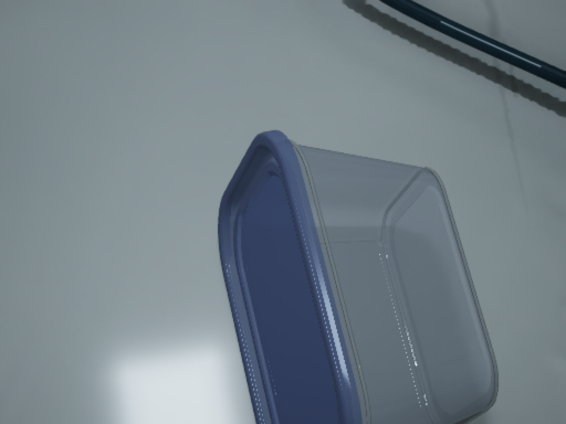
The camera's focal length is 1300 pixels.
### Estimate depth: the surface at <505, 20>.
69.6 centimeters

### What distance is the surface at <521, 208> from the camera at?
65.7 centimeters

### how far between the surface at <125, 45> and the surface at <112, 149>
6.0 centimeters

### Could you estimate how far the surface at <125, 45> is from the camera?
68.3 centimeters

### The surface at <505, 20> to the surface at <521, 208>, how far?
10.8 centimeters

